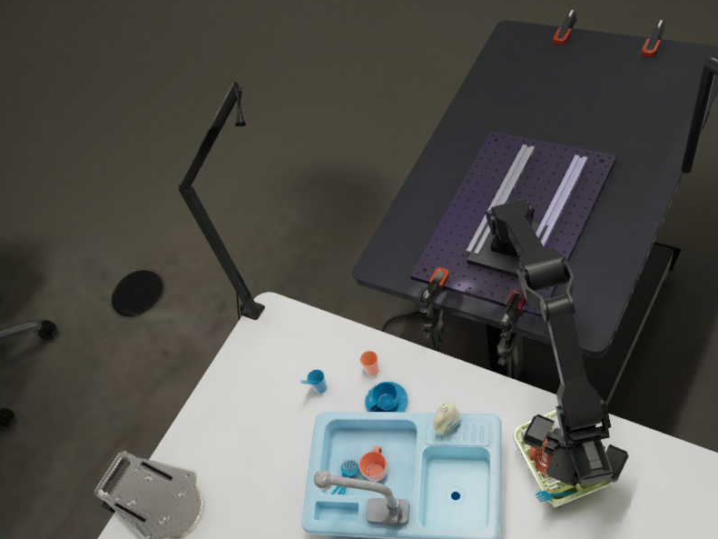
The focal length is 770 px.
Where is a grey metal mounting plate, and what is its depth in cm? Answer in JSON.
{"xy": [151, 499], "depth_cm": 178.0}
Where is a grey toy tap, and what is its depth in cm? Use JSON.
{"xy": [395, 514], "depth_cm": 147.7}
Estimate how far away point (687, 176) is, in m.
2.603
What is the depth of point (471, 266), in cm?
172.3
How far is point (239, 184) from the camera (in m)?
3.147
